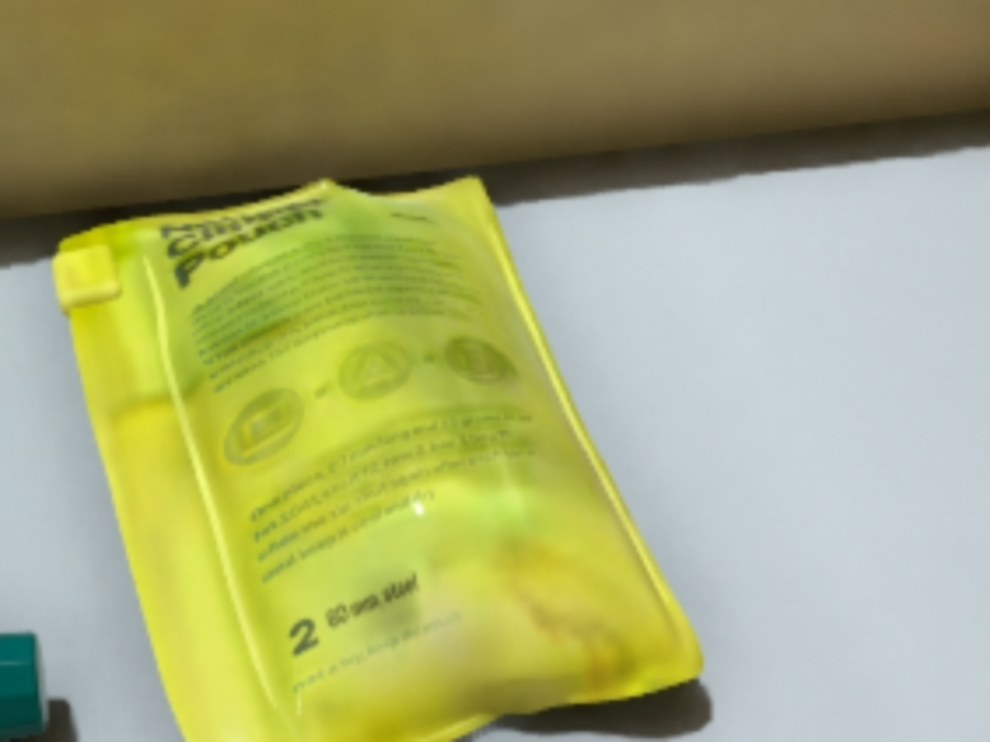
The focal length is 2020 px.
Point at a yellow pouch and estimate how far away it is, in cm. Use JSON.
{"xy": [449, 488], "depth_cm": 23.3}
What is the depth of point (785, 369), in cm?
29.0
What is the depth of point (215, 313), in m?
0.258
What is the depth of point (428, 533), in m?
0.230
